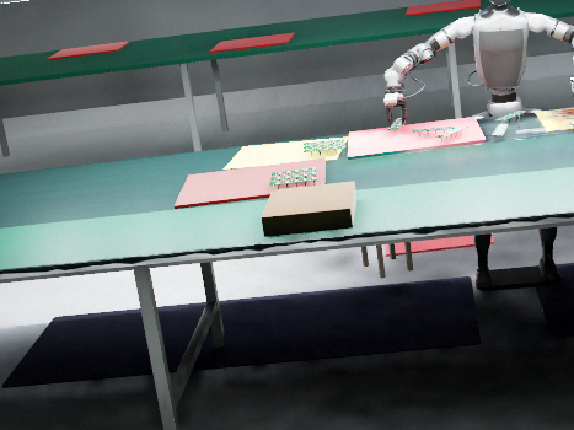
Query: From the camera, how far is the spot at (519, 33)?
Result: 14.0 feet
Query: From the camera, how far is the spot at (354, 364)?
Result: 13.4 feet
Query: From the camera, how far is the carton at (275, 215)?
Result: 10.7 feet
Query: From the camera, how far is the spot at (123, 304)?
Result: 16.6 feet
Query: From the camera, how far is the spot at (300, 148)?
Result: 14.1 feet
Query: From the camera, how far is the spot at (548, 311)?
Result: 14.1 feet
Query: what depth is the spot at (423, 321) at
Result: 14.3 feet
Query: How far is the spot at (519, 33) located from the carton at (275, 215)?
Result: 5.0 feet
